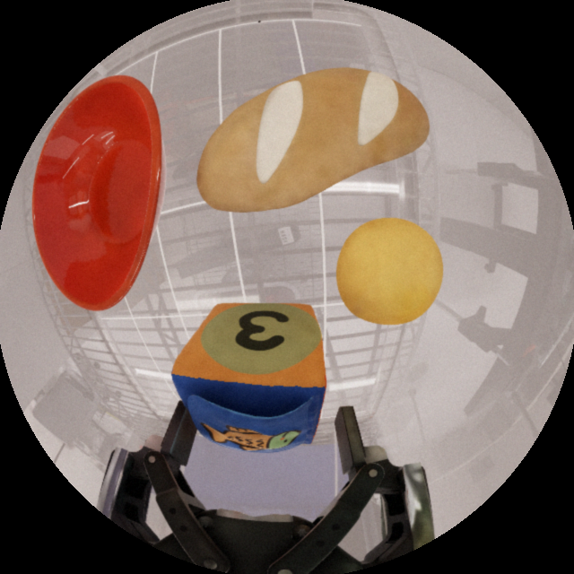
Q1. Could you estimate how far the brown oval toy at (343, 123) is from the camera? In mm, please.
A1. 61 mm

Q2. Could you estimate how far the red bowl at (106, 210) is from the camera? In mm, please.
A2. 114 mm

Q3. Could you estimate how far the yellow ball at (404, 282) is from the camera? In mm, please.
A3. 79 mm

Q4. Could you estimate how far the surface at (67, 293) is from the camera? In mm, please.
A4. 88 mm

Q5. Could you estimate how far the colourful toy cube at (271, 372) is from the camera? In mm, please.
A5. 84 mm

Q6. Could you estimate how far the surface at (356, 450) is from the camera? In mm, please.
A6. 69 mm

